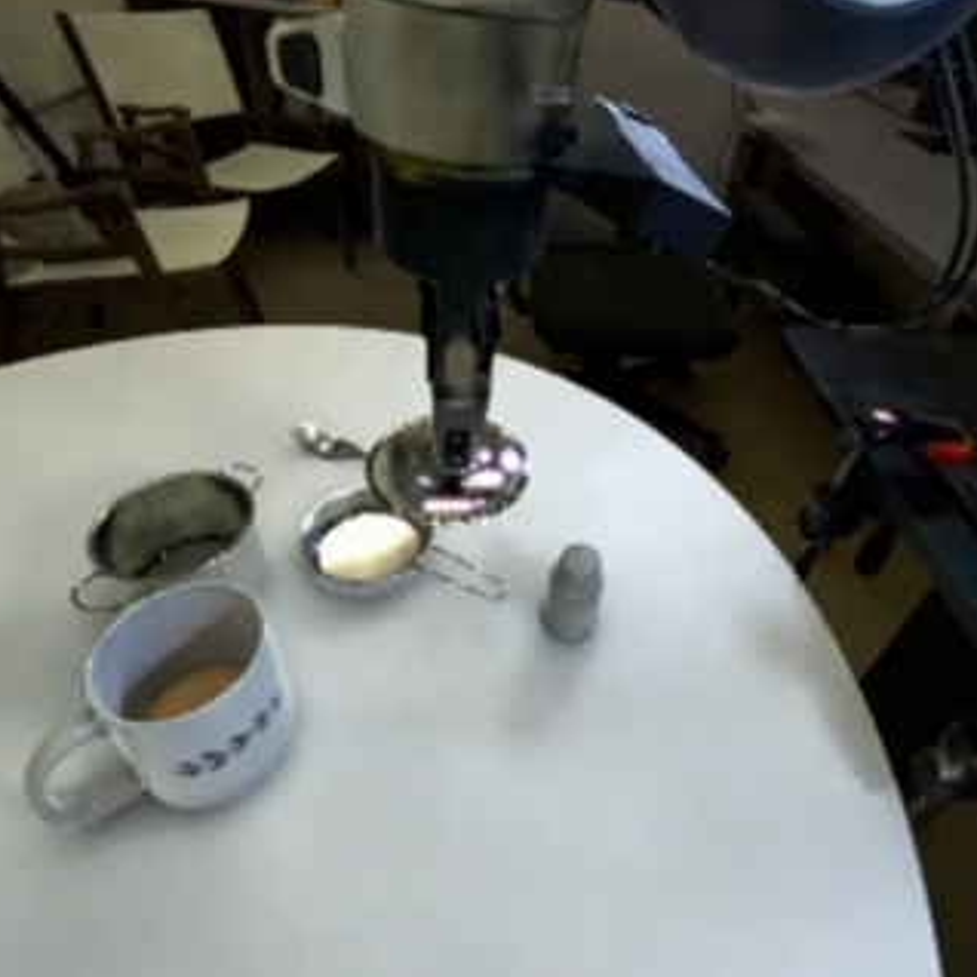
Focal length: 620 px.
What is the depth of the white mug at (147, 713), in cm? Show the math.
Physical size ≈ 10.7 cm
Opposite edges: (118, 617), (175, 804)
Size in pixels = √((175 − 118)² + (804 − 617)²) = 195 px
Depth = focal length × physical size ÷ size in pixels = 620 × 10.7 ÷ 195 = 34.0 cm
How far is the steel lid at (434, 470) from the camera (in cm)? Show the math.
Physical size ≈ 9.2 cm
Opposite edges: (366, 470), (527, 470)
Size in pixels = 527 − 366 = 161 px
Depth = focal length × physical size ÷ size in pixels = 620 × 9.2 ÷ 161 = 35.4 cm
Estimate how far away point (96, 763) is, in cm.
35.9
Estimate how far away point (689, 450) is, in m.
1.78
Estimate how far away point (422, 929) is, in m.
0.32
